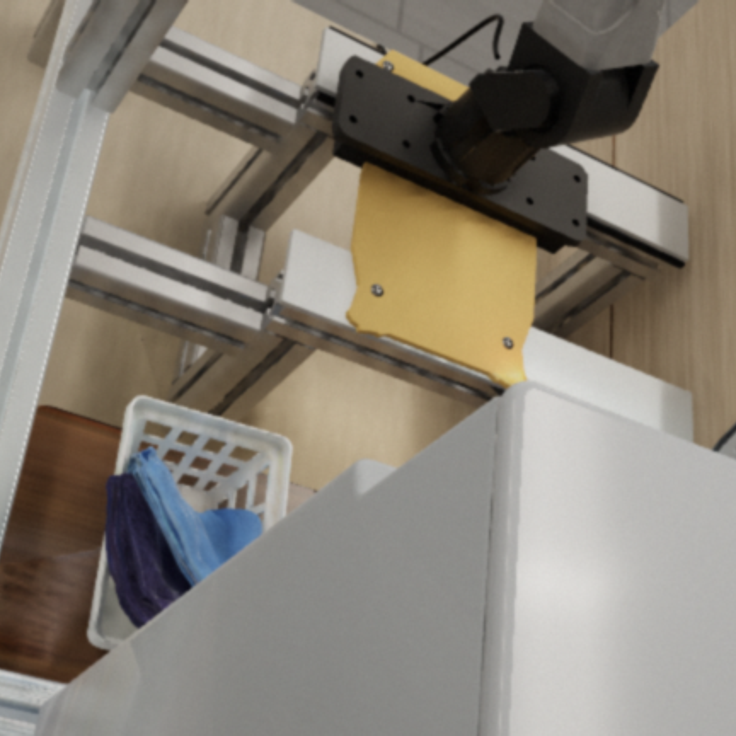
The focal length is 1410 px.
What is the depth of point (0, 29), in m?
1.086
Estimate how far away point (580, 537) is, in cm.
39.5
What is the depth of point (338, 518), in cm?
47.9
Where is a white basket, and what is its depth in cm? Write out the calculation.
Location: (155, 409)
Edges: (121, 440), (287, 488)
Span in pixels = sqrt((287 - 121)**2 + (488 - 440)**2) = 173 px
True span ~ 10.3 cm
Distance from the camera = focal length * true span / span in pixels = 1410 * 10.3 / 173 = 83.9 cm
